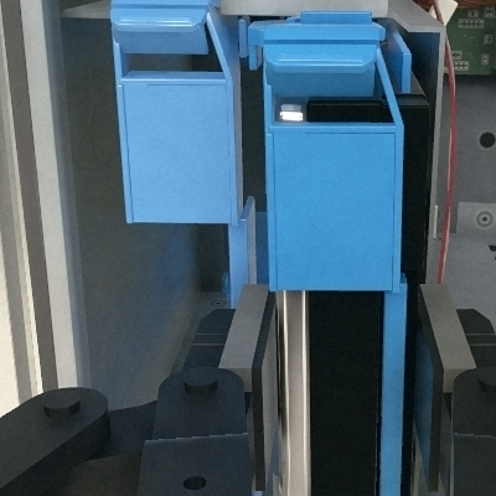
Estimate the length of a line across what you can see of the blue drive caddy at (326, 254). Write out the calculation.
Real size ≈ 2.5 cm
Edges: (267, 258), (423, 249)
Size in the image = √((423 − 267)² + (258 − 249)²) = 156 px
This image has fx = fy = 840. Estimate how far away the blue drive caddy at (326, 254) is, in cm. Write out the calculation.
Distance = focal length × real size ÷ size in the image = 840 × 2.5 ÷ 156 = 13.5 cm
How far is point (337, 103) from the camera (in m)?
0.13
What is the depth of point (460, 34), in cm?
28.3
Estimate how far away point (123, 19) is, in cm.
14.1
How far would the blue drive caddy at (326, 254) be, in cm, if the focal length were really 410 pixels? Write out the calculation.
Distance = focal length × real size ÷ size in the image = 410 × 2.5 ÷ 156 = 6.6 cm
